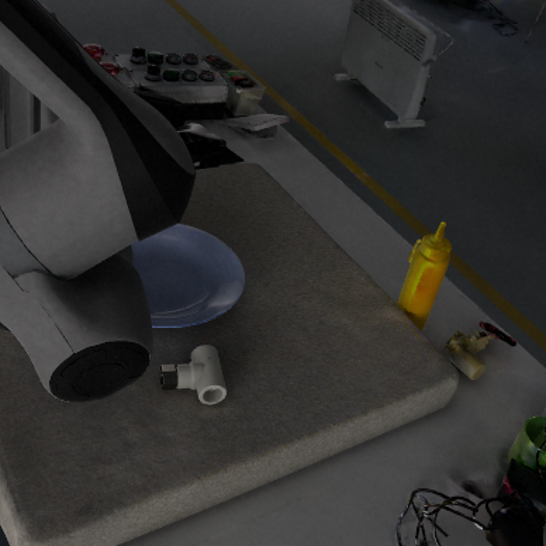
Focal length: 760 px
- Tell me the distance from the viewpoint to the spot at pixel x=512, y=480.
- 82 centimeters
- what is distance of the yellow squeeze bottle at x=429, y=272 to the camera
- 94 centimeters
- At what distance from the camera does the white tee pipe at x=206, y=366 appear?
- 81 centimeters
